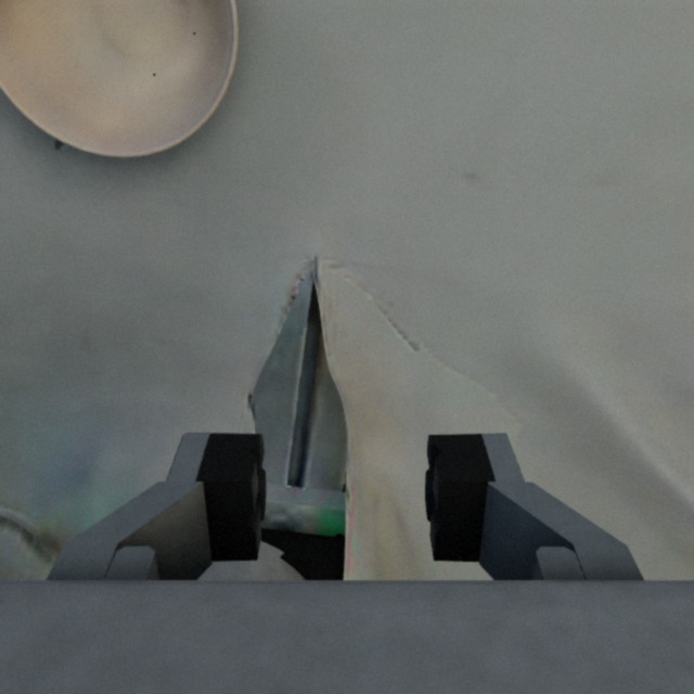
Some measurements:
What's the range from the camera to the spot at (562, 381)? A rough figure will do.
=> 46 centimeters
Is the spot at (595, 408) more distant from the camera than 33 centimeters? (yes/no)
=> Yes
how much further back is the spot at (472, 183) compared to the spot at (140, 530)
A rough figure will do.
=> 30 centimeters
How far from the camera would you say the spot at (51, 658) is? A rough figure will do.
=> 8 centimeters
